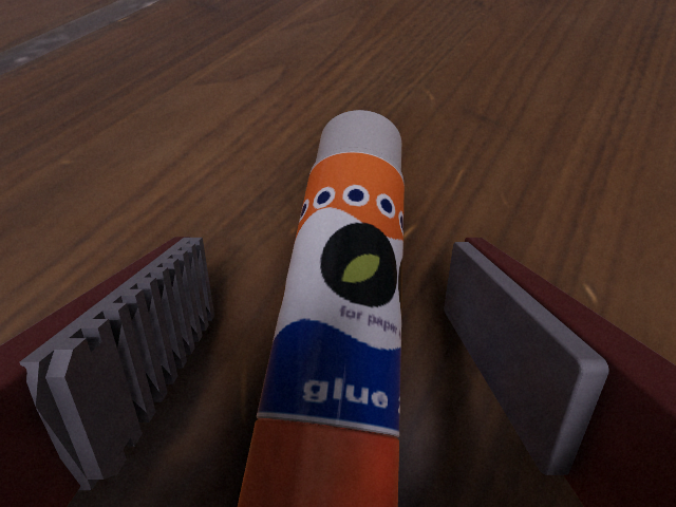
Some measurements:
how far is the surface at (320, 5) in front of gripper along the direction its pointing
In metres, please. Around 0.145m.
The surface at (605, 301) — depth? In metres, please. Around 0.090m.
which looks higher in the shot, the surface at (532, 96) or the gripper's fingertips The surface at (532, 96).
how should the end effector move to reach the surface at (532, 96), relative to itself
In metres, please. Right 0.086m, up 0.044m, forward 0.083m.
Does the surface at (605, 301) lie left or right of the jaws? Right.
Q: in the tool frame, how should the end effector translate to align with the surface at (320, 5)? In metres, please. Left 0.005m, up 0.093m.
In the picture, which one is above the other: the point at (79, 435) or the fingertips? The fingertips.
